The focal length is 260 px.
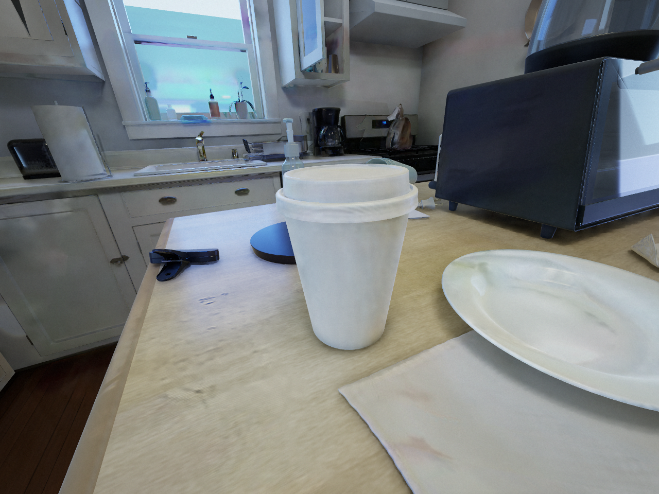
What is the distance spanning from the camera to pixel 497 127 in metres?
0.373

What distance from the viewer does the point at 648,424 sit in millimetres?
129

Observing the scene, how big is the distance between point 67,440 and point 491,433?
5.070ft

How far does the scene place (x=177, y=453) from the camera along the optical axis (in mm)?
129

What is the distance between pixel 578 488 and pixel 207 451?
0.545 feet

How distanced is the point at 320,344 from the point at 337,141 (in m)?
1.839

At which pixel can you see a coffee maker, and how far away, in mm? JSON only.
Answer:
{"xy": [324, 151], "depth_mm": 1816}

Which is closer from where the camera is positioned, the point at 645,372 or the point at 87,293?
the point at 645,372

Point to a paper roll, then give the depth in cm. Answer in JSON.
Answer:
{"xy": [64, 133], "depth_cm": 102.6}

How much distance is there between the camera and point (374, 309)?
169 mm

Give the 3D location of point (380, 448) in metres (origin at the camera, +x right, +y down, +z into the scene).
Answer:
(0.025, 0.099, 0.127)

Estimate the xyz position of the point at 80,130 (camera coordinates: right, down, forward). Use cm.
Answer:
(-102.4, -47.9, 106.0)

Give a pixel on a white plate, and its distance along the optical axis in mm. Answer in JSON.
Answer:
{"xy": [611, 321], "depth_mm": 193}

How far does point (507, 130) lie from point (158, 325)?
0.478m

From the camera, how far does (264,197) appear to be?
4.830 ft

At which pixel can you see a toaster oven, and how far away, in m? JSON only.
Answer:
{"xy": [581, 167], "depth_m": 0.296}

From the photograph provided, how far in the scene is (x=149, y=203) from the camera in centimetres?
124.5

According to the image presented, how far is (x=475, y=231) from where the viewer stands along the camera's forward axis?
15.44 inches

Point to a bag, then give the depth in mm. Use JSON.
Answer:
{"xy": [398, 136], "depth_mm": 1733}

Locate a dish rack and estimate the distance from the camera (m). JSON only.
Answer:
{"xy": [273, 153], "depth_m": 1.667}

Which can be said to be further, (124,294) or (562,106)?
(124,294)

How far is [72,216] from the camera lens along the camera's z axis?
1.148m

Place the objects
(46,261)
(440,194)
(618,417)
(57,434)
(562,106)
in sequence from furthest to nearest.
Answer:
(46,261)
(57,434)
(440,194)
(562,106)
(618,417)
